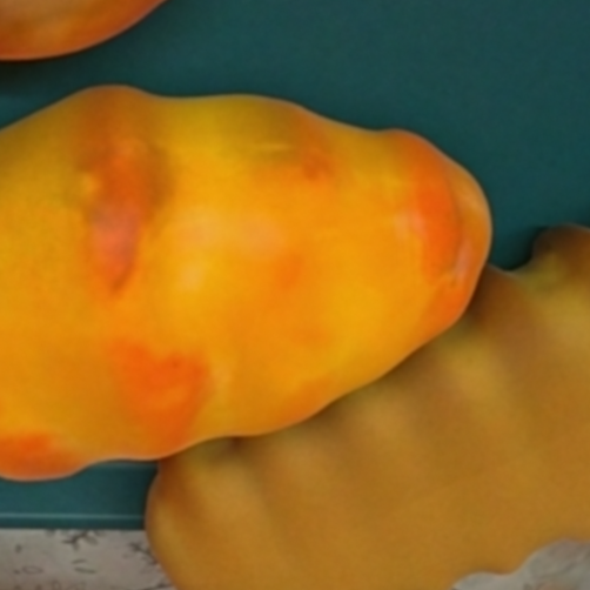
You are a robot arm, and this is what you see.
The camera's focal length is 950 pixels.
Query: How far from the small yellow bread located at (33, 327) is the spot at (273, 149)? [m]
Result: 0.044
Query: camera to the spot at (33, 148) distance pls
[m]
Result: 0.139
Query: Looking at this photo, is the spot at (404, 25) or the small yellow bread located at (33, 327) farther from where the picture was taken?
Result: spot at (404, 25)
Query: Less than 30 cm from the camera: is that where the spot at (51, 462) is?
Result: yes
